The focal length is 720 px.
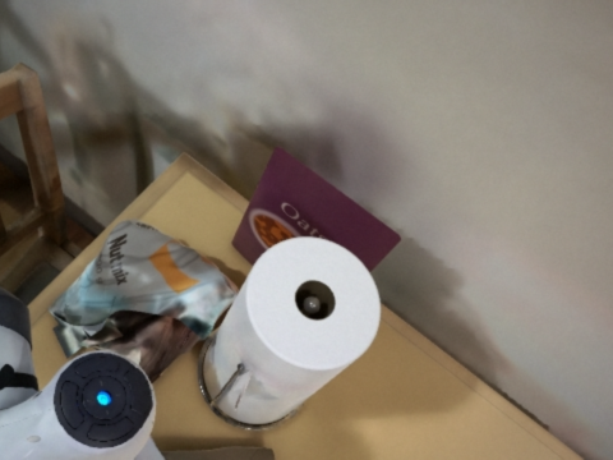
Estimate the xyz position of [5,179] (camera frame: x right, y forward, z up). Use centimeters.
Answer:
(-75.7, 179.7, 12.7)

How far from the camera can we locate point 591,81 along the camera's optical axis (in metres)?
0.69

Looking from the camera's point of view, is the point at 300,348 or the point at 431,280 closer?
the point at 300,348

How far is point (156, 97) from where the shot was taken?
1.17 metres

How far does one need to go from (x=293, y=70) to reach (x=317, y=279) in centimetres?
32.8

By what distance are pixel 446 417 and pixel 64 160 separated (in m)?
1.01

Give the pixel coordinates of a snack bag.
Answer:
(148, 277)

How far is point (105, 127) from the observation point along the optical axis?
4.428 feet

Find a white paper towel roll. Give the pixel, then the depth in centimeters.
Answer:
(294, 349), 69.0 centimeters

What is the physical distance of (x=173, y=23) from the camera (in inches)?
39.73

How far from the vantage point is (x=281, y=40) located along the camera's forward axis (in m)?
0.90

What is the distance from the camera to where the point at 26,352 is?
560 mm

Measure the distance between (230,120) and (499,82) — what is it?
0.46 meters

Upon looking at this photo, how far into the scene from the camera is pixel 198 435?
2.992ft

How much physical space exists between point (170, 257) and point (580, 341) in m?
0.56

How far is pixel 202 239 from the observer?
102.8 cm

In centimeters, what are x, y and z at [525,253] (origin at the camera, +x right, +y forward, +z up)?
(27.7, 91.8, -3.0)

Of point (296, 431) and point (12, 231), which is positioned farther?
point (12, 231)
